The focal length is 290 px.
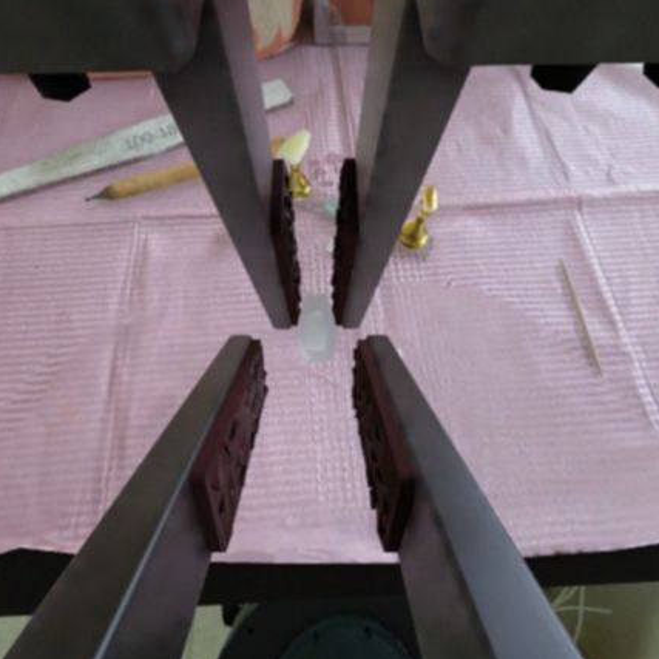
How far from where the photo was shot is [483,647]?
19 mm

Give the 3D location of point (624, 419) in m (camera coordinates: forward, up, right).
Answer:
(0.127, -0.042, 0.125)

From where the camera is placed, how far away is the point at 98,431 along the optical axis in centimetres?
11.0

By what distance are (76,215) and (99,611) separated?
0.634ft

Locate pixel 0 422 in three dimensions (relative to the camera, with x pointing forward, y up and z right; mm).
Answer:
(109, -41, -139)

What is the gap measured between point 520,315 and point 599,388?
1.76 inches

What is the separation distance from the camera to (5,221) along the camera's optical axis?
0.148 metres

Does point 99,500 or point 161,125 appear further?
point 161,125

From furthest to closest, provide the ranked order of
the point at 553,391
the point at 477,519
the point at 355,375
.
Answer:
the point at 553,391
the point at 355,375
the point at 477,519

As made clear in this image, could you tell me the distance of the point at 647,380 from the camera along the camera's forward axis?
0.442ft

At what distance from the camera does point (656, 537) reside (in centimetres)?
10.9

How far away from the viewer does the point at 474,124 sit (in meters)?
0.194

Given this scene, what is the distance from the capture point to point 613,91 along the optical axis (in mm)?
212

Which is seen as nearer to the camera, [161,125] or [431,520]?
[431,520]

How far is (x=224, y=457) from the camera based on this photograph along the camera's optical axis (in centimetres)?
3.8

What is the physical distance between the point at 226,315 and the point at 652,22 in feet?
0.441

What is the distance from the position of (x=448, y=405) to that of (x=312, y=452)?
6.2 cm
